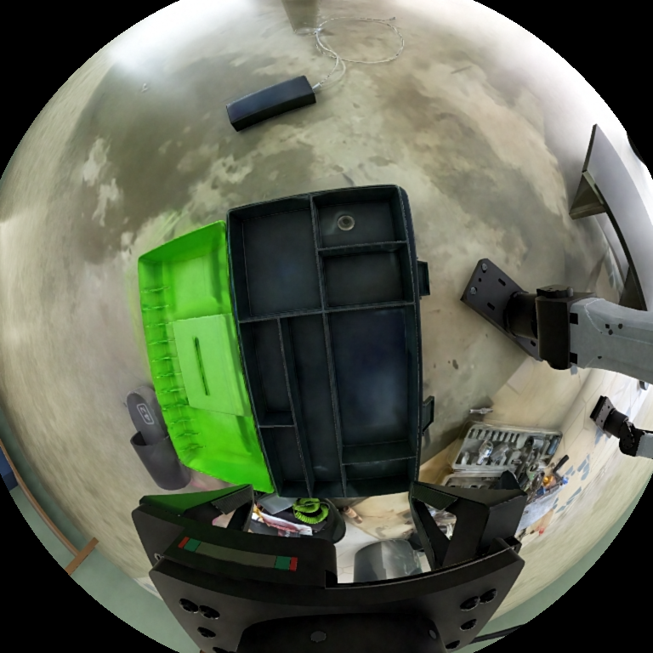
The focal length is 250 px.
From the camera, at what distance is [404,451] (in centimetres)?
26.3

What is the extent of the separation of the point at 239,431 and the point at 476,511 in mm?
368

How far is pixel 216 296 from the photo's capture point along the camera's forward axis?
0.326m

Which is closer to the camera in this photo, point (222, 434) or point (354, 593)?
point (354, 593)

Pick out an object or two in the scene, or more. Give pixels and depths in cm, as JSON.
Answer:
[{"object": "black power bank", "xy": [258, 100], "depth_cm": 27.4}, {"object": "black organizer box", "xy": [224, 423], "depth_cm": 36.4}, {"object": "compartment tray", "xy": [330, 406], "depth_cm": 28.8}, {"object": "green coiled cord", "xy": [301, 506], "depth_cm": 37.8}]

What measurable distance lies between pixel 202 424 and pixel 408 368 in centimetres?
35.2

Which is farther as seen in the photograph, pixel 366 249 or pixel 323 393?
pixel 323 393

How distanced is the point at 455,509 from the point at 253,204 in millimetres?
294

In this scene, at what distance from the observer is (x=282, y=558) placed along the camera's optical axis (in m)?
0.044

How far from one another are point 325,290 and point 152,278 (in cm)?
29.8

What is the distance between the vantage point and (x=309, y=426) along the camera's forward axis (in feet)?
0.963

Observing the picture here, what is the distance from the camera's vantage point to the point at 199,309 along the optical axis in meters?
0.341

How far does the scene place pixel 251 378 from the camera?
0.262 m

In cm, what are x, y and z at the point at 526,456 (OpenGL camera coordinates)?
(38.6, -25.0, -31.7)

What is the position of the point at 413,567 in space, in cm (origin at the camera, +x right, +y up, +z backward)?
(18.1, -50.1, -31.4)

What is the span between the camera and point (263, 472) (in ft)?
1.105

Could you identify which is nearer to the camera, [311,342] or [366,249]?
[366,249]

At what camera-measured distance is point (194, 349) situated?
12.94 inches
